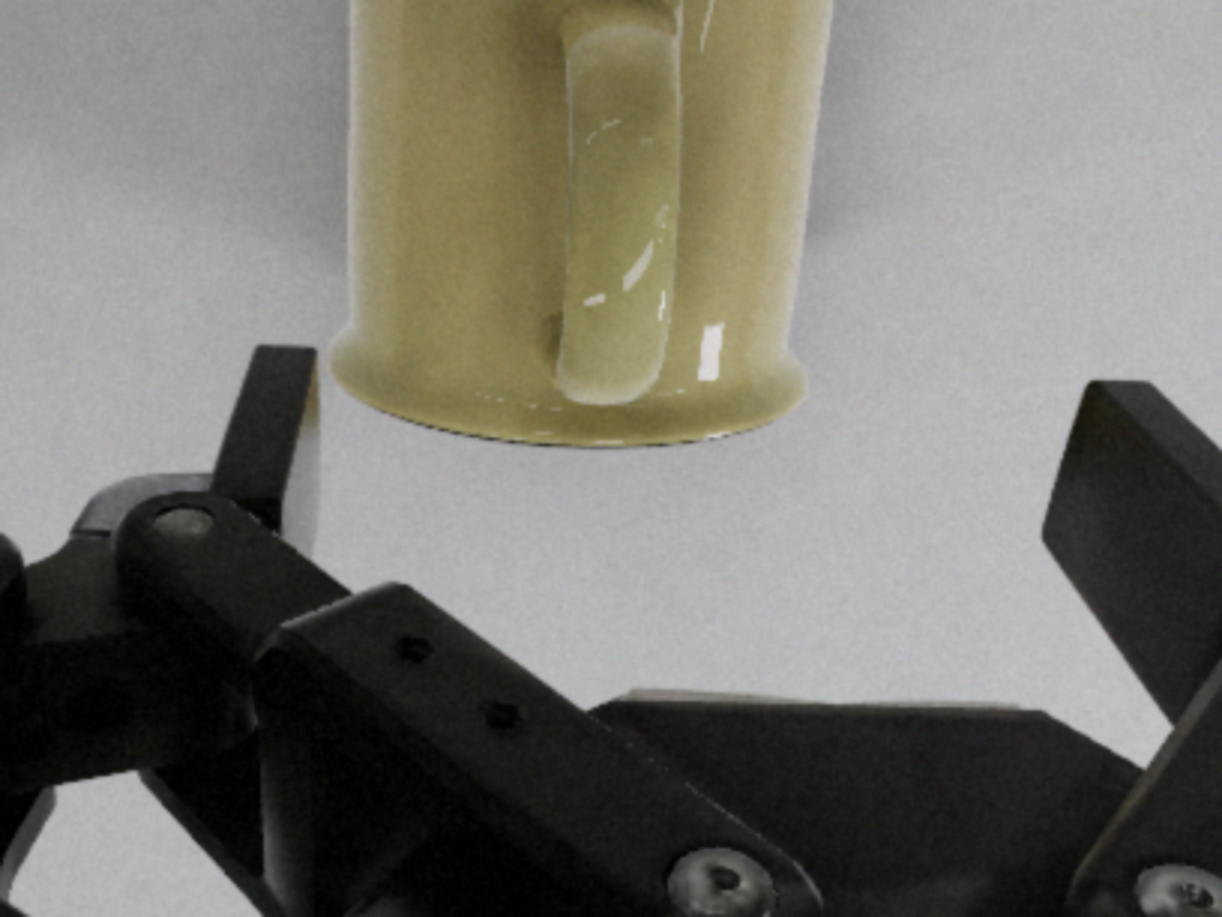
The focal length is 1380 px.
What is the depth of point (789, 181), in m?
0.239
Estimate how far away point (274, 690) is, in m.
0.097
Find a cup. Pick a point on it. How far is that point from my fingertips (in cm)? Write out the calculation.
Where the fingertips would meet: pixel (675, 389), depth ≈ 17.0 cm
Cup: pixel (624, 184), depth ≈ 19.0 cm
Ahead = object depth - fingertip depth = 19.0 - 17.0 = 2.0 cm
Right of the fingertips ≈ -0.4 cm
Down from the fingertips ≈ -3.0 cm
Straight-line distance = √(ahead² + right² + down²) = √(2.0² + (-0.4)² + (-3.0)²) = 3.6 cm
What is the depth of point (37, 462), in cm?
34.9
